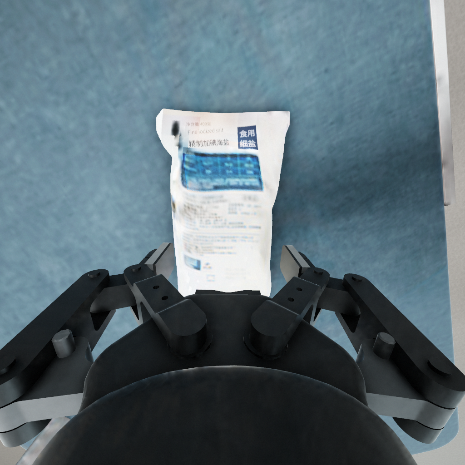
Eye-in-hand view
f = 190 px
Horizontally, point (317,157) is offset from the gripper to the right.
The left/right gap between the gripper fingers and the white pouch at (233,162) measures 5 mm right.
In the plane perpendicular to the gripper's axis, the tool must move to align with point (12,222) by 231 mm left and 10 mm up.
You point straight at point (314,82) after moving 77 mm right and 136 mm up.
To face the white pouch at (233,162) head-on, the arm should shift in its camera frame up.
